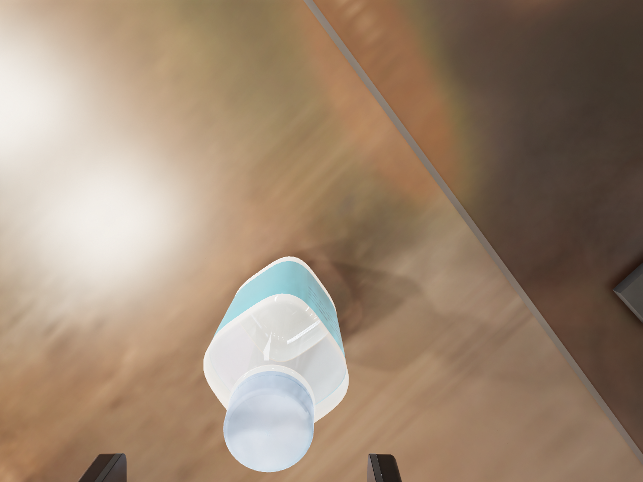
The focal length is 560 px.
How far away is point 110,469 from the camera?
0.137 meters

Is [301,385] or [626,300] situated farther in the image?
[626,300]

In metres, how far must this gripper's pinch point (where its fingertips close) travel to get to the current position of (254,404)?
0.030

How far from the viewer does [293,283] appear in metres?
0.265

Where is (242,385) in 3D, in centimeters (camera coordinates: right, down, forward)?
(-2.8, 5.0, 19.4)

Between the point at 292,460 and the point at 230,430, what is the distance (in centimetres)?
2.3

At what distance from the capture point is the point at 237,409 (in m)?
0.184

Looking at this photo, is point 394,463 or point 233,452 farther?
point 233,452

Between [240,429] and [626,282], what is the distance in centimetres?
27.9

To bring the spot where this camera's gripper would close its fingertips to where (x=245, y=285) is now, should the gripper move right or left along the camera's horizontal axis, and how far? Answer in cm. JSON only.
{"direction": "left", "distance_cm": 2.4}

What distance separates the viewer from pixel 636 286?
34.8cm

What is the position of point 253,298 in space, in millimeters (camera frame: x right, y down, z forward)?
(-32, 27, 260)

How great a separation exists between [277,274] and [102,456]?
152 mm

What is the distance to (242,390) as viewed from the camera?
189 millimetres

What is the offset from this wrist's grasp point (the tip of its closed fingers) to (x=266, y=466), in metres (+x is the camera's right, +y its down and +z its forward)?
(0.002, 0.009, 0.031)

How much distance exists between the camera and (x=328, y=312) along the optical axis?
28.3cm

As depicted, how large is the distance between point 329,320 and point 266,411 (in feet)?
0.300

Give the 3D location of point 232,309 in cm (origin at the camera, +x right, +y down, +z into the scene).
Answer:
(-4.4, 3.4, 27.4)

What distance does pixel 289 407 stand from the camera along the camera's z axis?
7.26 inches

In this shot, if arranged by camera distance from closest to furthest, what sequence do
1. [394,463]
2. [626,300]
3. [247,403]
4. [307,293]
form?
[394,463]
[247,403]
[307,293]
[626,300]

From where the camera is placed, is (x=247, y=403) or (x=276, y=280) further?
(x=276, y=280)

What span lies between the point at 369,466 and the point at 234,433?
0.058m

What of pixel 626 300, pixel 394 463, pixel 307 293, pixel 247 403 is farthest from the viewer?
pixel 626 300

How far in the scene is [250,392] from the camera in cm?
18.4

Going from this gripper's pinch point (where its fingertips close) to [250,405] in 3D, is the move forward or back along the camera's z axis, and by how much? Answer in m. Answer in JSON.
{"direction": "forward", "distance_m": 0.027}

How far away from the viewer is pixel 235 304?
280 mm
